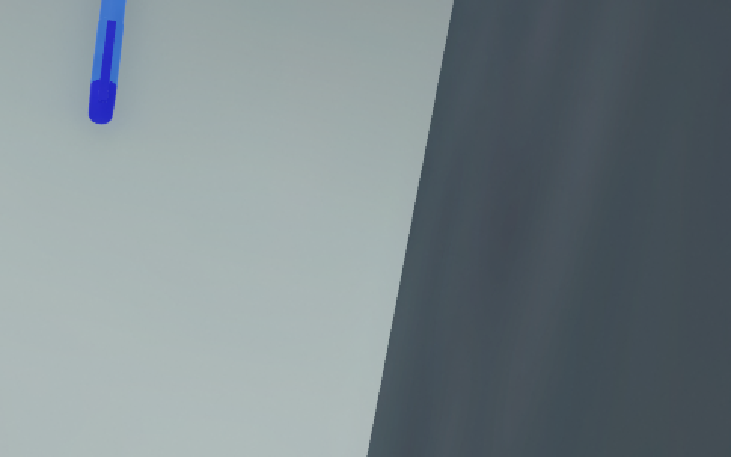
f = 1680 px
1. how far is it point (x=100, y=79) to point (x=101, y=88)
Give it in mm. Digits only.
3
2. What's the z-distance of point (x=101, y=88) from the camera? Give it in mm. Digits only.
497
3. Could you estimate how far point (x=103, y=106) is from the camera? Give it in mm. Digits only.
497
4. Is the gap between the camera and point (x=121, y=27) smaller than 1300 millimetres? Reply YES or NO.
YES
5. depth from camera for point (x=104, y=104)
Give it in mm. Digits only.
497
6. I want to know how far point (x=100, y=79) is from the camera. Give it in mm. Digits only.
499
